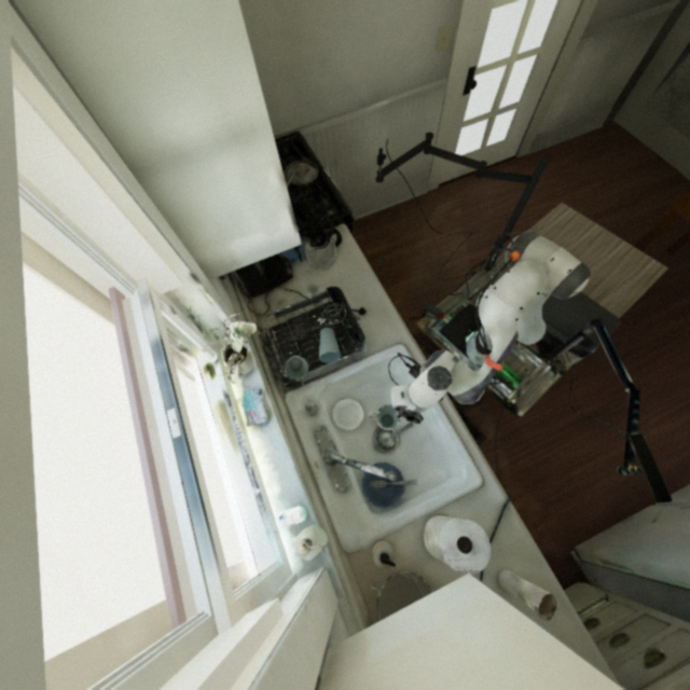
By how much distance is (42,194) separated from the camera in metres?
0.562

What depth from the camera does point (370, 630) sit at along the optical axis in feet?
2.268

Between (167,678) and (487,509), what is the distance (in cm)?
108.9

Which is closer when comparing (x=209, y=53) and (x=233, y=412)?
(x=209, y=53)

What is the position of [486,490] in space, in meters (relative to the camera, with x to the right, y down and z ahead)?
(0.507, 0.519, 1.222)

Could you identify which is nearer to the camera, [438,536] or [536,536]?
[438,536]

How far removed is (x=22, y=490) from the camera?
187mm

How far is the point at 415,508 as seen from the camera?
1.202 m

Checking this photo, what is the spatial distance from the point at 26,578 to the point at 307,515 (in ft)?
2.961

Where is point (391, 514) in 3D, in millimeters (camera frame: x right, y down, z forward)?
(170, 617, 1241)

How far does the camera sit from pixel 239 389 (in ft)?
3.803

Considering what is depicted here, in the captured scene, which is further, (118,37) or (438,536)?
(438,536)

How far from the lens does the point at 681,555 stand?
1.263m

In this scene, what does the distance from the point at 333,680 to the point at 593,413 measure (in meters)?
2.290

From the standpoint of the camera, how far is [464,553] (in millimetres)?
906

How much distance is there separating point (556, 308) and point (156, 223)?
149.6 centimetres

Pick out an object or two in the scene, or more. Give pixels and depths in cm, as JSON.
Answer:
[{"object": "glass carafe", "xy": [322, 243], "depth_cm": 154.6}, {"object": "white dish", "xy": [348, 411], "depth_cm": 154.5}, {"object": "light blue cup", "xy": [329, 347], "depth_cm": 134.4}, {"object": "sponge pack", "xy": [257, 410], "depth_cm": 110.4}, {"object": "soap bottle", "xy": [385, 559], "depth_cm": 100.2}, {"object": "white paper towel roll", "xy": [475, 559], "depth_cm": 90.1}]

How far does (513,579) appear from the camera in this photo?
101.9 cm
